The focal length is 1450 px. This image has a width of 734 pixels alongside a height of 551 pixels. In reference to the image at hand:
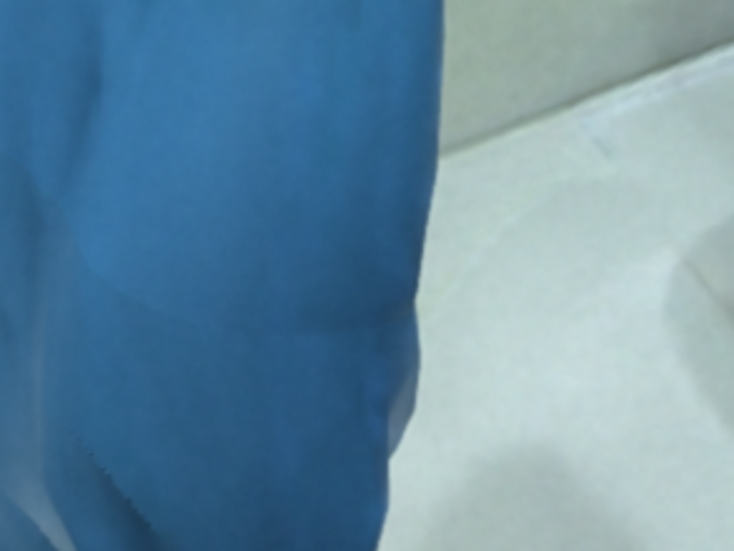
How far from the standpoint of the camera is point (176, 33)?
7.6 centimetres

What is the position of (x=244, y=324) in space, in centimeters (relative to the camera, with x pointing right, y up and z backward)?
(-0.6, -0.2, -7.4)

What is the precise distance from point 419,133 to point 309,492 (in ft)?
0.067

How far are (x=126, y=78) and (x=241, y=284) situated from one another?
13mm

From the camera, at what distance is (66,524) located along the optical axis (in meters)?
0.081

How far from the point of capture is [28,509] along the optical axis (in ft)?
0.282

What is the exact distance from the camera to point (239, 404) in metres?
0.076

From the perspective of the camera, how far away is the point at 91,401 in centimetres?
7.6

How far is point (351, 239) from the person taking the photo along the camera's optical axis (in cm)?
7.6

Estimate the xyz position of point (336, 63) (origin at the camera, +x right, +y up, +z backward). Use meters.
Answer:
(-0.002, 0.011, -0.076)

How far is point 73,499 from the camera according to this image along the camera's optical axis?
8.0cm

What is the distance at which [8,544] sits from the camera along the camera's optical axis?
0.092 meters

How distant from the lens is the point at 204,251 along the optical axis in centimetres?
7.3

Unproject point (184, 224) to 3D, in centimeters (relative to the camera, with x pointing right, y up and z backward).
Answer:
(-0.9, 0.3, -7.3)
